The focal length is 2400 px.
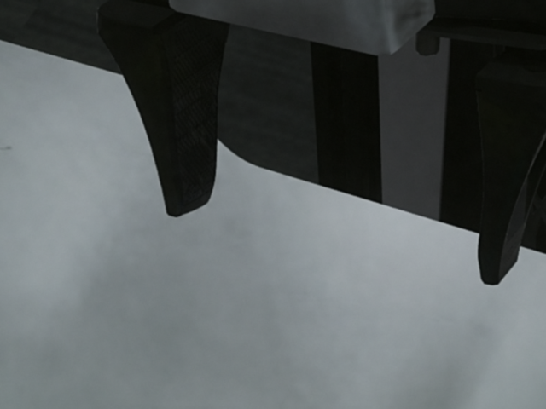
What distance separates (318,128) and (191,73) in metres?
0.728

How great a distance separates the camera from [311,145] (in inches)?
76.42

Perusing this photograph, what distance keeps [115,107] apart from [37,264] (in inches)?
3.32

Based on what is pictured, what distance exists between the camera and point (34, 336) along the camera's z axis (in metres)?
0.916

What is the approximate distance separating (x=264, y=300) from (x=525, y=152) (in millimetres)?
261

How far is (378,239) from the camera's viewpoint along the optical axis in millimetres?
936

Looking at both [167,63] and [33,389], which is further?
[33,389]

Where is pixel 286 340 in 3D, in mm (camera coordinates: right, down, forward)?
(5, 51, 908)

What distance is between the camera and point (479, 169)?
1.677 metres

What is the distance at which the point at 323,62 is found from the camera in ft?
4.596

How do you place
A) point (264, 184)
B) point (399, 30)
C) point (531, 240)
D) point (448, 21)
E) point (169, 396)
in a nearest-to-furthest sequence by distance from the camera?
point (399, 30)
point (448, 21)
point (169, 396)
point (264, 184)
point (531, 240)

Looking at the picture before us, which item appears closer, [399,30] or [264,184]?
[399,30]

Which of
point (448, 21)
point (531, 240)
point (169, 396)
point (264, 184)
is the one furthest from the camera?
point (531, 240)

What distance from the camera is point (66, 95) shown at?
99.2 cm

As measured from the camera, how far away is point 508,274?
922 millimetres

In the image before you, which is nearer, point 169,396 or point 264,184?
point 169,396

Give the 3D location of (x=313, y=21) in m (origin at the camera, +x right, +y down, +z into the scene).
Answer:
(0.010, -0.047, 0.613)

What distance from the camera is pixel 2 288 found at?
931 mm

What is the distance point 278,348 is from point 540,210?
23.6 cm

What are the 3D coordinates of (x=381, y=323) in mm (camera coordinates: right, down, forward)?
(41, 45, 911)

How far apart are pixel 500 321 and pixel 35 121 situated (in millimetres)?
213

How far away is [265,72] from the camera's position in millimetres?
1993

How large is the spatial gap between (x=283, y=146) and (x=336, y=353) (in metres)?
1.043
